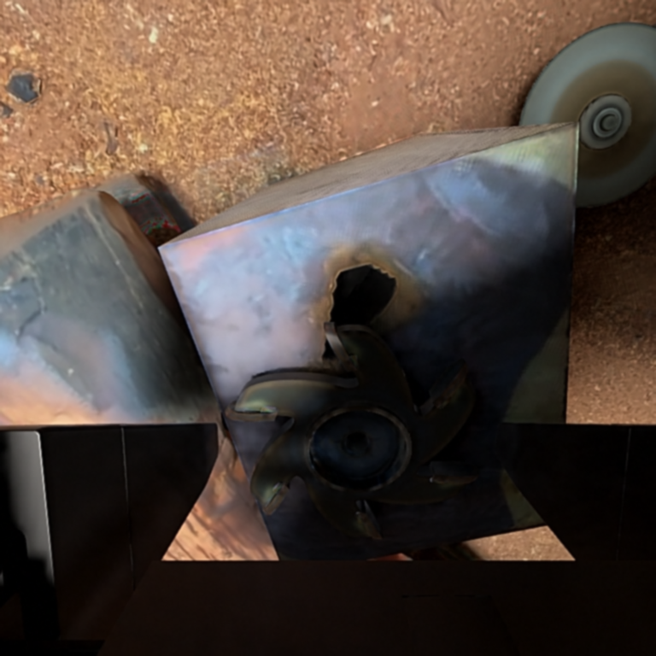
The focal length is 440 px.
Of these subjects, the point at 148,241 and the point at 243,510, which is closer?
the point at 148,241

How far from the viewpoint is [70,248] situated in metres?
0.199

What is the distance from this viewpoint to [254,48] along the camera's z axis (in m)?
0.286

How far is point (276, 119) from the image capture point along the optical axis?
30.1 cm

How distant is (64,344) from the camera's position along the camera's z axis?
195mm

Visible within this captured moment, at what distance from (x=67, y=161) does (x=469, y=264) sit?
0.957 ft

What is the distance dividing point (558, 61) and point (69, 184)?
1.009 feet

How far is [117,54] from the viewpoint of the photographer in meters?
0.291

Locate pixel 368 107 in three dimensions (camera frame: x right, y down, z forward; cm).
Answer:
(2.9, -15.8, 31.4)

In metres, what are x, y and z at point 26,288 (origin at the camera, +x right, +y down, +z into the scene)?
(-0.131, -0.017, 0.190)

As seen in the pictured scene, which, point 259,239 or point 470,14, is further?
point 470,14

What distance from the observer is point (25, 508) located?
0.064 meters

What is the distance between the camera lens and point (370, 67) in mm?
301

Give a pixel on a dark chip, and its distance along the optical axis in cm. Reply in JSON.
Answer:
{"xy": [24, 83], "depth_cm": 28.9}

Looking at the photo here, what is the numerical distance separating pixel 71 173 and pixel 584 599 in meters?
0.348

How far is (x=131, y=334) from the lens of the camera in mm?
212

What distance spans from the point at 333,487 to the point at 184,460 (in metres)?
0.050
